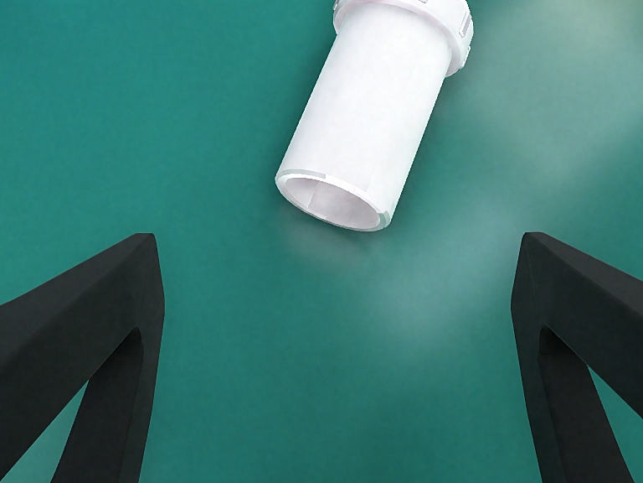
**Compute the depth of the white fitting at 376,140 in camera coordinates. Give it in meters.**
0.143 meters

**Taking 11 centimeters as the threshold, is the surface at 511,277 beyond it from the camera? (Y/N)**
Y

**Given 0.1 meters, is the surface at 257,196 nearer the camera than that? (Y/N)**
N

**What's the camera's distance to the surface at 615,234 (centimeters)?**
16.5 centimeters

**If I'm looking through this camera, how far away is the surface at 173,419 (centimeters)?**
14.6 centimeters

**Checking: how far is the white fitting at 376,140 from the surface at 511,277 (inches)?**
1.7 inches

